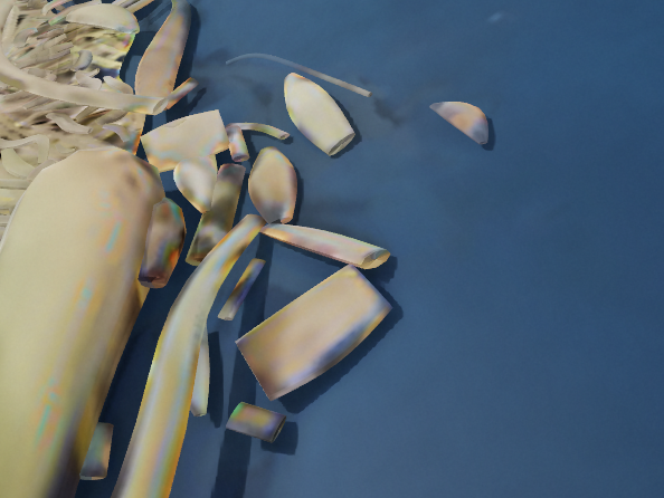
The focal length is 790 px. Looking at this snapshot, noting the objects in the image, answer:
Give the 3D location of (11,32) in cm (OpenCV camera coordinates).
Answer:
(-13.6, -9.2, 32.7)

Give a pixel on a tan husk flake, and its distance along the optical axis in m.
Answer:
(351, 315), 0.146 m

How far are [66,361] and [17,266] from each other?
0.026 meters

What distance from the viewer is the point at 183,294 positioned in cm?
15.8

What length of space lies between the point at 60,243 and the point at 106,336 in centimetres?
2.3

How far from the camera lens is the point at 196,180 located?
0.629 feet

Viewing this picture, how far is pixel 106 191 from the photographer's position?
177 millimetres

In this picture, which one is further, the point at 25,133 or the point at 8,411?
the point at 25,133

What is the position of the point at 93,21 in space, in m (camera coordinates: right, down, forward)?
(-0.083, -0.079, 0.269)

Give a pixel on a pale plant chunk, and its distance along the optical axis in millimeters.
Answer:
[309, 106], 197 millimeters

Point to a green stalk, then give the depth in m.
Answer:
[15, 461], 0.140 m

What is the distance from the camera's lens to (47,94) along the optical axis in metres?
0.219

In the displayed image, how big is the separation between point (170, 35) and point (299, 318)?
0.143 meters

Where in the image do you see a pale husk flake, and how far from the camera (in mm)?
(265, 171), 186 mm

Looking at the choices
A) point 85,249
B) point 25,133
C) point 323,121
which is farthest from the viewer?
point 25,133

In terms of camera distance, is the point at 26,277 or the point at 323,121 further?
the point at 323,121

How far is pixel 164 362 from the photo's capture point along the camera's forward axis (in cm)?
14.5

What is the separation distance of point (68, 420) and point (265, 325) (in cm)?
4.2

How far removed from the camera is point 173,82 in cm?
24.1

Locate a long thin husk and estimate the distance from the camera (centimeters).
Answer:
(153,468), 13.1 centimeters

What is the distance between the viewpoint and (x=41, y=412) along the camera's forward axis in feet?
0.482

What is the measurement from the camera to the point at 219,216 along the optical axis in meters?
0.186
